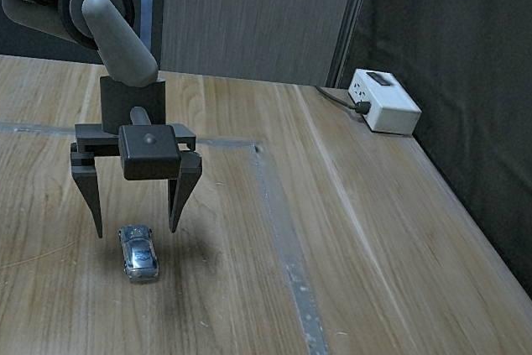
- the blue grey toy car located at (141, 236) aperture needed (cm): 2.9
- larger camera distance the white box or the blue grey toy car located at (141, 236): white box
